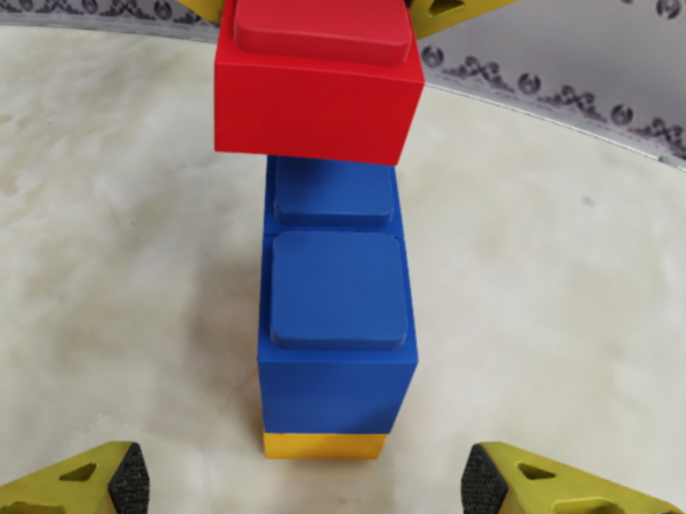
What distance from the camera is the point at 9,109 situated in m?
0.25

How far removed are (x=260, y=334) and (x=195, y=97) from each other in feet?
0.56

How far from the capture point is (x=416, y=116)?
257 mm

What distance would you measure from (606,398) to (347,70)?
14.4 cm

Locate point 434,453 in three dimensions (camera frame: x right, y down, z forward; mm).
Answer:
(27, 55, 166)

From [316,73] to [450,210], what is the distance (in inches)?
5.61

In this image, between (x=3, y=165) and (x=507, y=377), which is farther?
(x=3, y=165)

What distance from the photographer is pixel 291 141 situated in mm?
101

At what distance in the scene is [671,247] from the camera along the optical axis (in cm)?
22.5

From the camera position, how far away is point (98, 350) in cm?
17.7

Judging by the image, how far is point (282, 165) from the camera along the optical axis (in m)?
0.14

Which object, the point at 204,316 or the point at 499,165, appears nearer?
the point at 204,316

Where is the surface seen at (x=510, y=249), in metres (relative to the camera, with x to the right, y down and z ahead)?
(0.061, -0.004, 0.215)

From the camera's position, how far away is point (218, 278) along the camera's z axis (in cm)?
19.7

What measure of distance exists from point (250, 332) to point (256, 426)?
0.104 ft

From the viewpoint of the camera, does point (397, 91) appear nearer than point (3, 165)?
Yes

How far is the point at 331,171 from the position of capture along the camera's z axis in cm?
14.2
